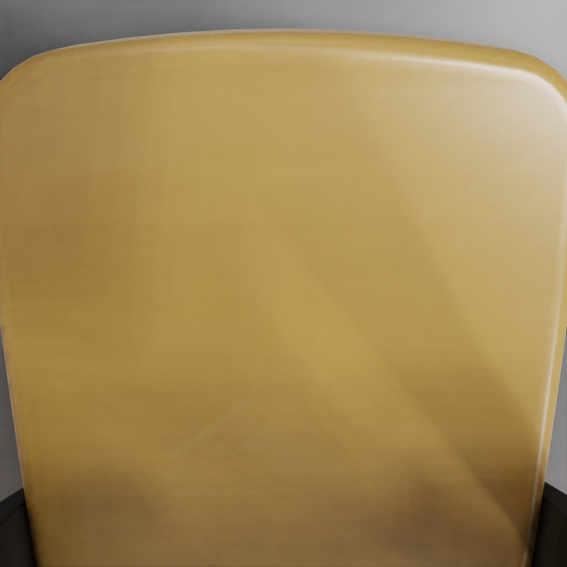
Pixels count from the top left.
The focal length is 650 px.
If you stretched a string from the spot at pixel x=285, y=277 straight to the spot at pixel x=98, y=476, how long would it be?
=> 41 mm
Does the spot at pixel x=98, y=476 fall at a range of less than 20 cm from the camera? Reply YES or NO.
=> YES
